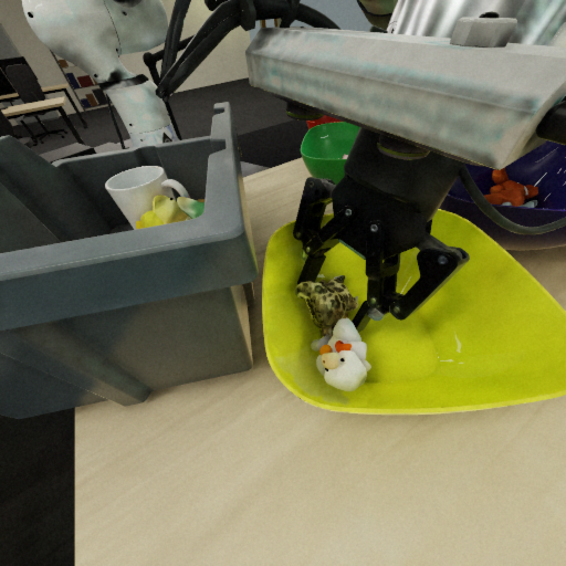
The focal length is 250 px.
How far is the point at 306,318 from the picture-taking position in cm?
25.4

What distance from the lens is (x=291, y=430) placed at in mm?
200

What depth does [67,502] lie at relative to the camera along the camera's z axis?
2.924 ft

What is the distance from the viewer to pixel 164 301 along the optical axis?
0.144m

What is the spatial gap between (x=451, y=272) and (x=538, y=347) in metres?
0.084

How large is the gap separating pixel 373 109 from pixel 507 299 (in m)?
0.193

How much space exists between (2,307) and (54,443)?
1.406m

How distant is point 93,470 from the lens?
195 millimetres

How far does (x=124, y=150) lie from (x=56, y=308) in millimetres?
357

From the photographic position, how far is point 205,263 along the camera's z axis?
0.352 feet

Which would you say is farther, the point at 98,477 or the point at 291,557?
the point at 98,477

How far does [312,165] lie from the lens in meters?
0.390

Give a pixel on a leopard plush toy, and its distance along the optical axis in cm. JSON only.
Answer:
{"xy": [334, 294], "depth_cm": 23.4}

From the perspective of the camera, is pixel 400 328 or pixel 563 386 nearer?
pixel 563 386

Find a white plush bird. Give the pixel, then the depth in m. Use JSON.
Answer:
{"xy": [342, 358], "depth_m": 0.186}

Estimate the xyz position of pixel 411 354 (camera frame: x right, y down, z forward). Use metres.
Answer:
(0.119, 0.066, 0.229)

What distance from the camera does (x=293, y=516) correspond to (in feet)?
0.541

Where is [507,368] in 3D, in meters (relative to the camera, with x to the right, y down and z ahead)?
(0.160, 0.061, 0.177)

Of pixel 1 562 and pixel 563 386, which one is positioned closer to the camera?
pixel 563 386
